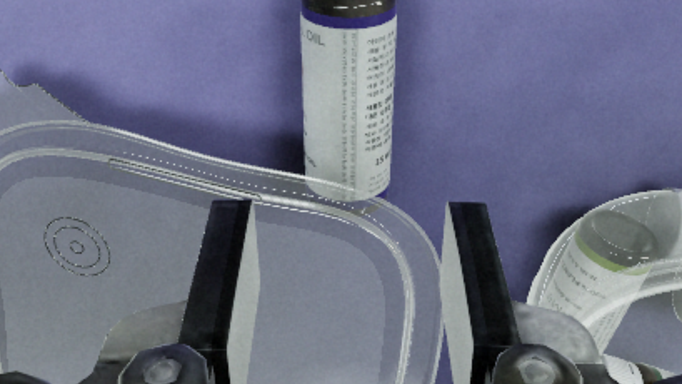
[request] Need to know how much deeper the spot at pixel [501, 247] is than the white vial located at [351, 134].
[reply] 5.3 cm
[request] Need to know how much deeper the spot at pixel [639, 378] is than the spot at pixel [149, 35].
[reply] 4.9 cm
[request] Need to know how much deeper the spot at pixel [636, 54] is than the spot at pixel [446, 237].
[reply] 6.8 cm
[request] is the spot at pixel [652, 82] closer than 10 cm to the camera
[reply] nope
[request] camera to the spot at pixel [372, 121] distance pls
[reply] 19.7 cm
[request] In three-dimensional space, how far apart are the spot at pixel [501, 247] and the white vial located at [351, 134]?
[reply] 8.0 cm
